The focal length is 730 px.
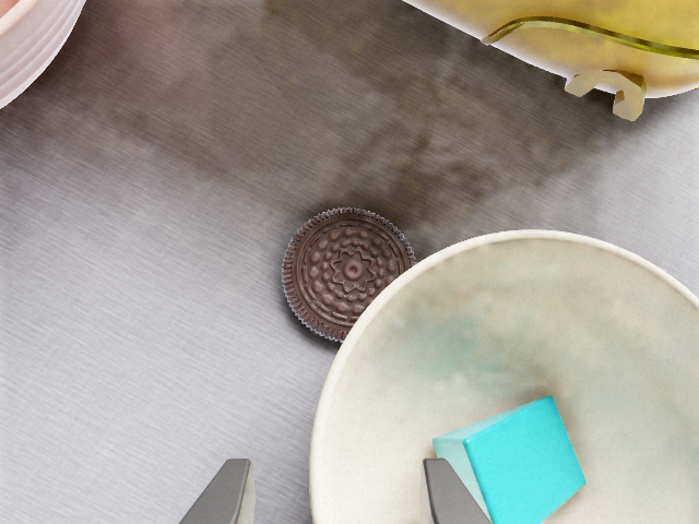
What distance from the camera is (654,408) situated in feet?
0.699

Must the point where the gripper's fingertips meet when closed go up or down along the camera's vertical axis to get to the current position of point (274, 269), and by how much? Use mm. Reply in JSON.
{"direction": "up", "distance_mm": 35}

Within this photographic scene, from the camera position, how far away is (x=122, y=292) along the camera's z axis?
22.7 centimetres

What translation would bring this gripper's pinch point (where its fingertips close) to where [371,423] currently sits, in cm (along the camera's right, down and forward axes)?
(0.9, 0.9, 8.5)

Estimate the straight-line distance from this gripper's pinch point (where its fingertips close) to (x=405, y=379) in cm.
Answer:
9.4

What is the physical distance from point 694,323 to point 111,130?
185 mm

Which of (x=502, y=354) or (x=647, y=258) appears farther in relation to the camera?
(x=647, y=258)

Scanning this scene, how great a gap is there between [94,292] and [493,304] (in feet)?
0.400

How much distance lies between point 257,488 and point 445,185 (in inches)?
4.62

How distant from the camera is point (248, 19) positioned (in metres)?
0.257

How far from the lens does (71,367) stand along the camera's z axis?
220 mm

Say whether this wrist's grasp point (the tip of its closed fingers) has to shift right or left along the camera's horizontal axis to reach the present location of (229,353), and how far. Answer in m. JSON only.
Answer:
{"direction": "left", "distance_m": 0.035}

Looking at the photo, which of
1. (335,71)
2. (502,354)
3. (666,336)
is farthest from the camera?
(335,71)

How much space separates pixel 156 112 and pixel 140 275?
0.056 meters

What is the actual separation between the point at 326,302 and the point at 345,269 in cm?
1.3

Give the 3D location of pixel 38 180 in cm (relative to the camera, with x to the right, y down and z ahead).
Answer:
(-9.9, -2.6, 23.2)

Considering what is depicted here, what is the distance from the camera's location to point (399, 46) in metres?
0.263

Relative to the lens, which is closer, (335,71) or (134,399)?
(134,399)

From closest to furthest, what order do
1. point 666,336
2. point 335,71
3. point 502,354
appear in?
point 666,336 < point 502,354 < point 335,71

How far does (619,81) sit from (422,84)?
67mm

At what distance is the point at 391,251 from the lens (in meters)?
0.234

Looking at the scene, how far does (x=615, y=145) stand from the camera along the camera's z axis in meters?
0.266

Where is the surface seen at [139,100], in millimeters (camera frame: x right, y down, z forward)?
(-70, -54, 243)

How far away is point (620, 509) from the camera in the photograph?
0.216 meters

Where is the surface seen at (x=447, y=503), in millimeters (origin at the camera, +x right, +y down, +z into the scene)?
(15, 37, 111)

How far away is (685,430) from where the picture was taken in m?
0.207
